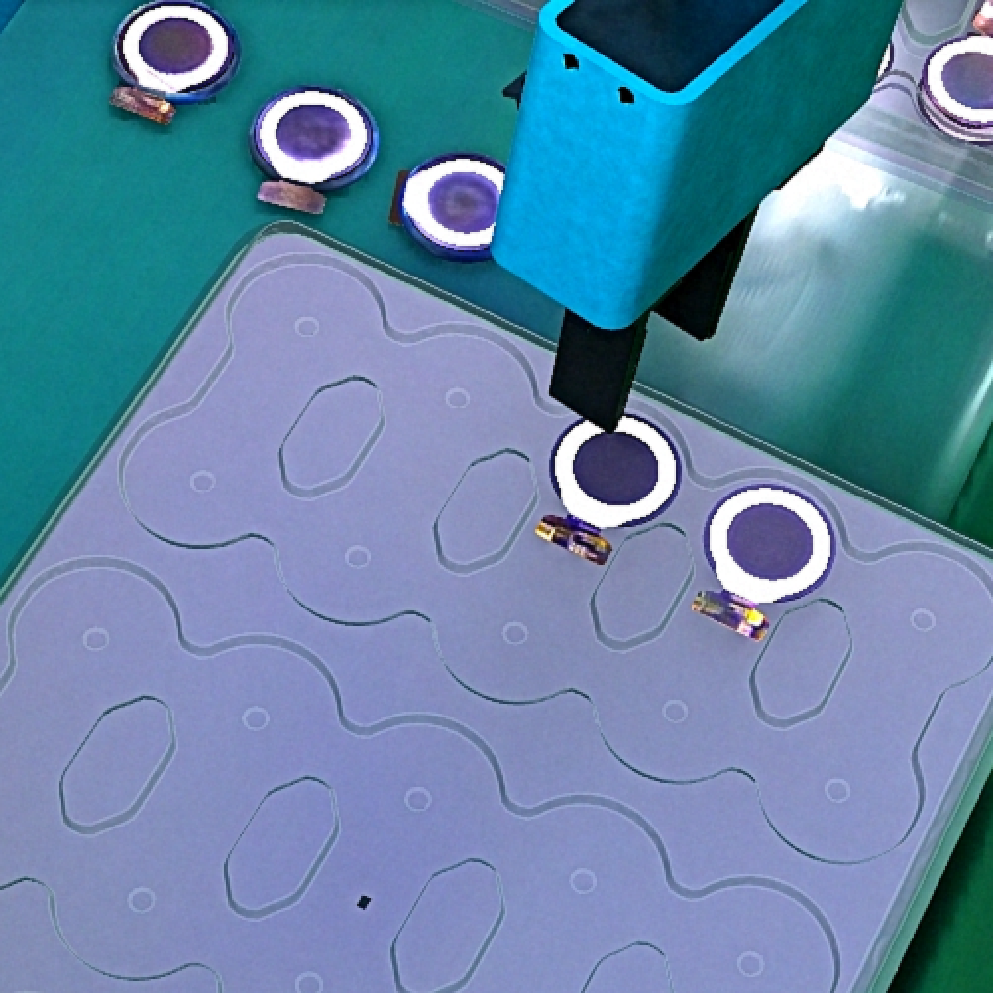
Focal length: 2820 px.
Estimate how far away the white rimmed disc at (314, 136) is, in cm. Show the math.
Physical size ≈ 4.3 cm
Opposite edges: (255, 136), (370, 136)
Size in the image = 370 − 255 = 115 px
Distance = focal length × physical size ÷ size in the image = 2820 × 4.3 ÷ 115 = 105.4 cm
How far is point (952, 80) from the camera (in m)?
1.099
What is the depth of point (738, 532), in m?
0.918
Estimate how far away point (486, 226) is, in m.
1.061
